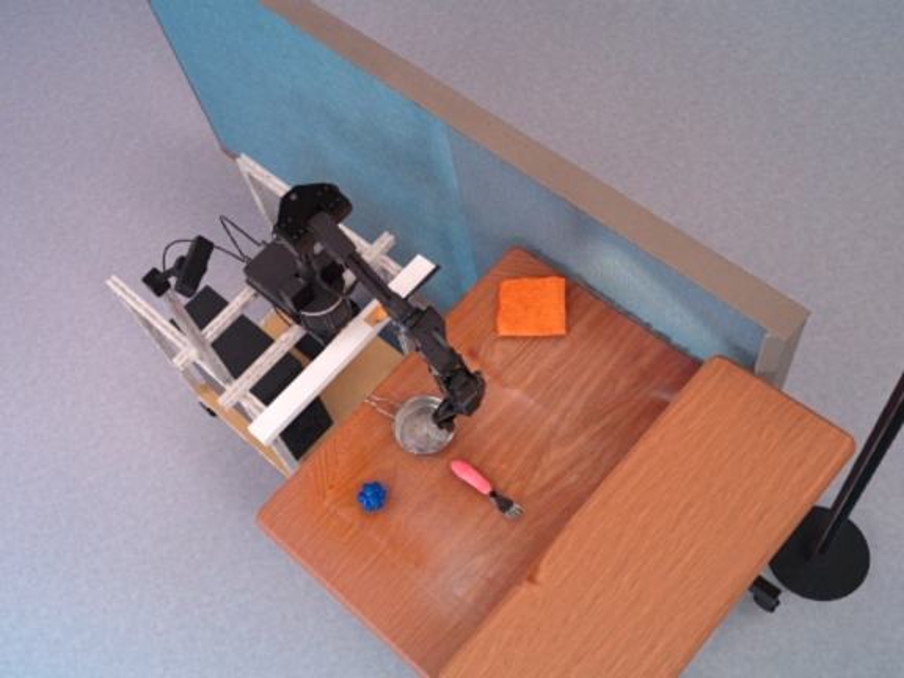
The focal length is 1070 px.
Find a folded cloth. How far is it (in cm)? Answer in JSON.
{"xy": [540, 305], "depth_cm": 175.2}
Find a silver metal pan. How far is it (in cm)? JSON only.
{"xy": [427, 441], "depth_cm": 168.8}
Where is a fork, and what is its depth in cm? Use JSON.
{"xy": [470, 477], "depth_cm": 162.8}
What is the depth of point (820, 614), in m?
2.038
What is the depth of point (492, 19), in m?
2.918
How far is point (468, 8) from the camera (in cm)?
295.5
